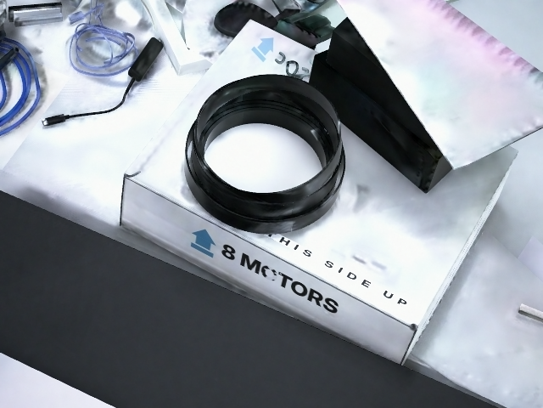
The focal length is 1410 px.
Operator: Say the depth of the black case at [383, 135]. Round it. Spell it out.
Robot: six feet
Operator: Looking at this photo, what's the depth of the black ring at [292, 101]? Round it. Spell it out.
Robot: six feet
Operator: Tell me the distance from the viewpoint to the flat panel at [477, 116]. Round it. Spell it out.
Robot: six feet
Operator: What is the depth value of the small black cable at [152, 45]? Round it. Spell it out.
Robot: seven feet
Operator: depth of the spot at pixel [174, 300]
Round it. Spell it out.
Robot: six feet
